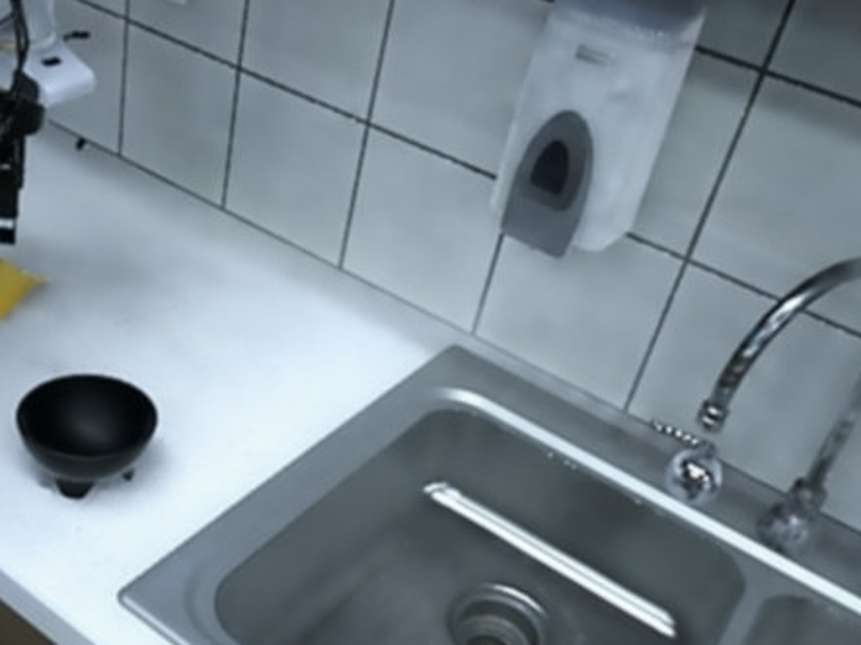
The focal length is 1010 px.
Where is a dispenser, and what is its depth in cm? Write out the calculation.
Pixel: (550, 203)
Endpoints: (530, 245), (578, 113)
Span in pixels = sqrt((578 - 530)^2 + (245 - 113)^2) = 140 px
Real span ≈ 13.9 cm
Distance = focal length * real span / span in pixels = 1010 * 13.9 / 140 = 100.3 cm
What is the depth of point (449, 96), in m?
1.134
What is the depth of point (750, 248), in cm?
100.7
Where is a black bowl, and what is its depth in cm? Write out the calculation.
Pixel: (69, 419)
Endpoints: (27, 453), (155, 405)
Span in pixels = sqrt((155 - 27)^2 + (453 - 405)^2) = 137 px
Real span ≈ 12.0 cm
Distance = focal length * real span / span in pixels = 1010 * 12.0 / 137 = 88.5 cm
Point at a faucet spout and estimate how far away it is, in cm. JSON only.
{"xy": [766, 330], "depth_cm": 77.2}
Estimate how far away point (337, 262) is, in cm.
131.5
